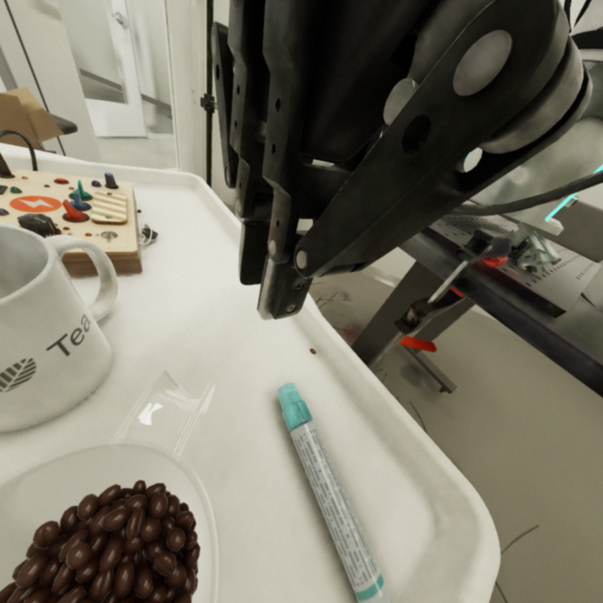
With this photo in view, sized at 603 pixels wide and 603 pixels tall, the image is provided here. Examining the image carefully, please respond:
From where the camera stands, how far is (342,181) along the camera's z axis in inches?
2.91

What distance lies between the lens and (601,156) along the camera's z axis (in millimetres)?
268

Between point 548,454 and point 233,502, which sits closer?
point 233,502

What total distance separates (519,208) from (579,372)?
0.163 metres

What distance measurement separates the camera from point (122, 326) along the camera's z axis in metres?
0.197

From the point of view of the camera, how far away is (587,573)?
78.7 centimetres

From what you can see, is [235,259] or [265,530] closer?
[265,530]

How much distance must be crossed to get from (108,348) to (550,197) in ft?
1.030

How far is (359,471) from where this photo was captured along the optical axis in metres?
0.167

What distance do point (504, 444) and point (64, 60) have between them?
2652 millimetres

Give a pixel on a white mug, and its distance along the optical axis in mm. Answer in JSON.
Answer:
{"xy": [13, 373], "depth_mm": 103}

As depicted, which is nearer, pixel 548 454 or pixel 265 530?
pixel 265 530

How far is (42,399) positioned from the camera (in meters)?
0.122

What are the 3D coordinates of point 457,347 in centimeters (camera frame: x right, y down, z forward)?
(112.8, 34.4, 159.3)

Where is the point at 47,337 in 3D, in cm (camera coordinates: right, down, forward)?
(-13.7, 2.0, 11.0)

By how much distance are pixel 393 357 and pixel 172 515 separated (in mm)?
1397

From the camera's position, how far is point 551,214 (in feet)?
0.990

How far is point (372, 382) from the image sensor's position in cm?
20.3
